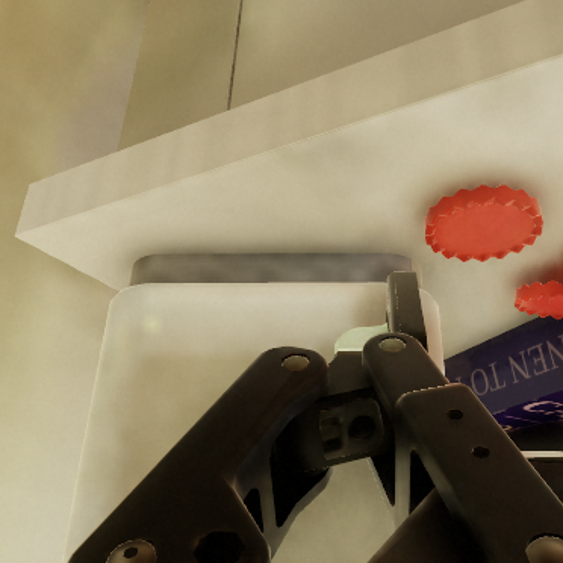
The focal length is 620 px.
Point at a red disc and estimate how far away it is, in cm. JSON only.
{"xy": [491, 220], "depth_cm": 16.8}
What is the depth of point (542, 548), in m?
0.068
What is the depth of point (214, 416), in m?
0.099
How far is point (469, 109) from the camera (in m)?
0.137
